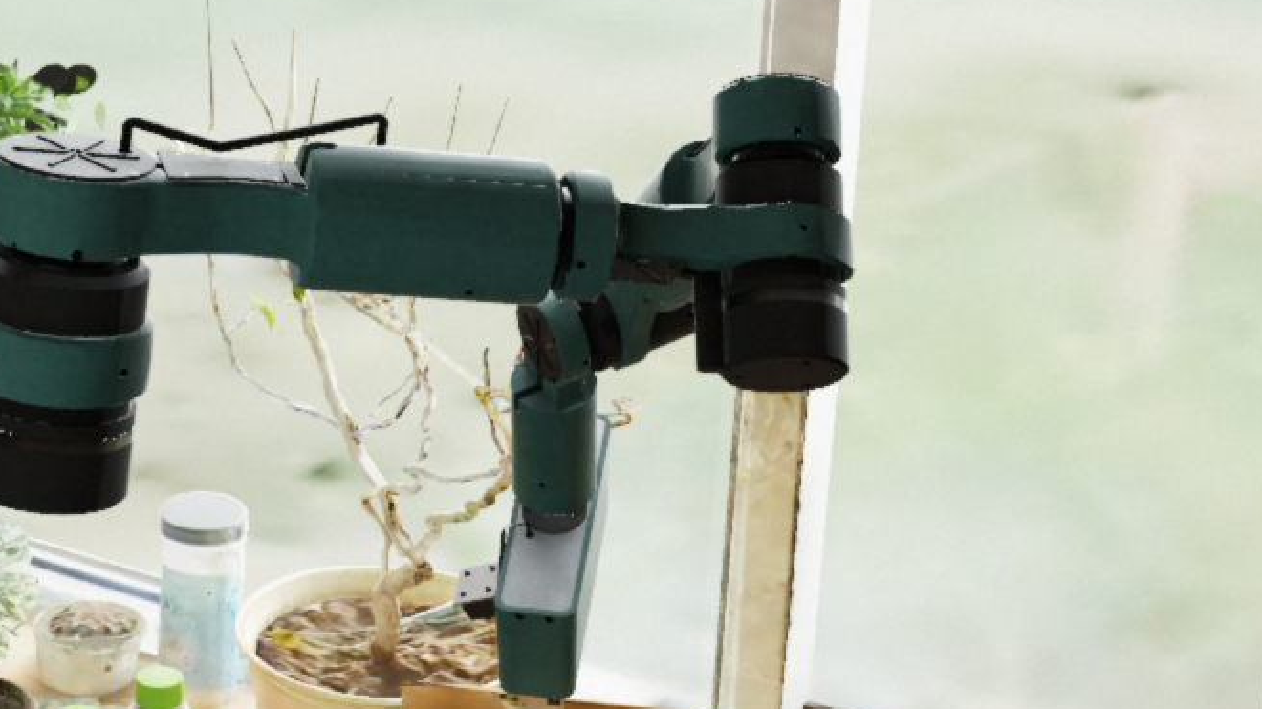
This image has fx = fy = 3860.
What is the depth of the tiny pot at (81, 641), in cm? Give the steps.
Actual size: about 7.4 cm
Opposite edges: (36, 647), (139, 647)
Size in pixels = 139 - 36 = 103 px
Depth = focal length * actual size / size in pixels = 3860 * 7.4 / 103 = 277.3 cm
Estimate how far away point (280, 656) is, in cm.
262.9
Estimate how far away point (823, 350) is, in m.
1.741
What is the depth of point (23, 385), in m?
1.671
